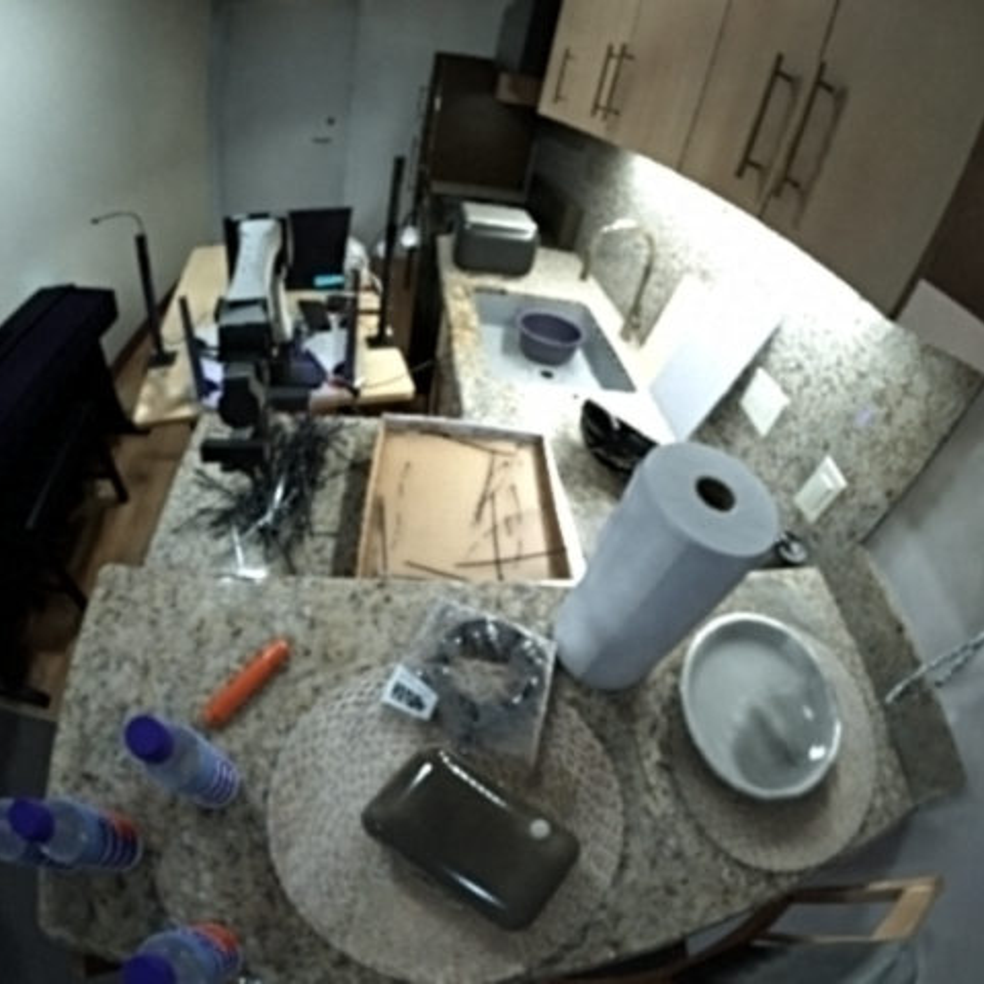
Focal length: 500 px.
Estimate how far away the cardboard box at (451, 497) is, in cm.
90.7
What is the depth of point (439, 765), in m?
0.407
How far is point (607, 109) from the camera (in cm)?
90.1
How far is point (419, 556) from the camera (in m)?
0.801
